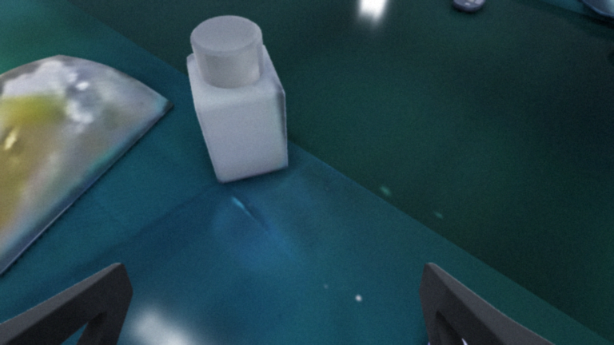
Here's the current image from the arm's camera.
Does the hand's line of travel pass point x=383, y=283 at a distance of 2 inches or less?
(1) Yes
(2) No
2
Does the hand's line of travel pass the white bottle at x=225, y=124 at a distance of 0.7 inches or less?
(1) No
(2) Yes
1
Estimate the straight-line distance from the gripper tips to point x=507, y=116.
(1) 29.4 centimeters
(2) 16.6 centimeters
1
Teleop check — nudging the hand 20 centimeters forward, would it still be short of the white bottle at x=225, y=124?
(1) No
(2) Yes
1
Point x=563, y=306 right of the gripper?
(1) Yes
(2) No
1
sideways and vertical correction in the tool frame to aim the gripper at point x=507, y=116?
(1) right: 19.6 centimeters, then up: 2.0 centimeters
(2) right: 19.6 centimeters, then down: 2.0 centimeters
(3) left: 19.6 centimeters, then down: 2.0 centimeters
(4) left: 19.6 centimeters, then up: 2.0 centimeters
2
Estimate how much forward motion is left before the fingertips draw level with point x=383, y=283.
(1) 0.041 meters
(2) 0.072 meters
2
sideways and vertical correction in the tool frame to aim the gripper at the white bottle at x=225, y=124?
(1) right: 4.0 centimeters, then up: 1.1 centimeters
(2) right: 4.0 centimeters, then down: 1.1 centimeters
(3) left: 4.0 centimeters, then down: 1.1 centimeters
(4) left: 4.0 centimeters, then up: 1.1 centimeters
4
